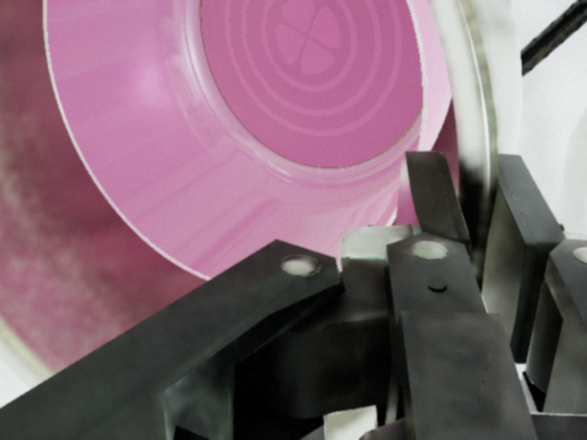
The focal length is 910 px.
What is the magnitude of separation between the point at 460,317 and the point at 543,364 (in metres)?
0.032

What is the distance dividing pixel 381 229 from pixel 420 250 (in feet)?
0.059

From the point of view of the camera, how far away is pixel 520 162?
6.36 inches

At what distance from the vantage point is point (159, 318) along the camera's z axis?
0.357 ft

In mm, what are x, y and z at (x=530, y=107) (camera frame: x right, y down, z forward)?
(82, -39, 317)

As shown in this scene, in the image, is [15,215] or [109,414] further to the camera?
[15,215]

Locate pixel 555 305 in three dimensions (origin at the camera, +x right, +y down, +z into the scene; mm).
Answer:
(37, 12, 127)

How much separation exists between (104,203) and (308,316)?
0.591ft

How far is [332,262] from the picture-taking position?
4.84 inches

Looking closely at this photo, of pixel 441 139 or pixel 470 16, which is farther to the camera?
pixel 441 139

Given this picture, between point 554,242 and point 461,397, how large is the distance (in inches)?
2.00

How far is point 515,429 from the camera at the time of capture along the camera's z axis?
0.088 metres

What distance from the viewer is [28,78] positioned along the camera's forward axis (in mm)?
274

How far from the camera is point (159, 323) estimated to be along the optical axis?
108 mm

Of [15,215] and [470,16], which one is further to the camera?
[15,215]

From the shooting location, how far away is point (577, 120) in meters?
0.309

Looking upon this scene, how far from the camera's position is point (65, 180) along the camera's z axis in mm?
282
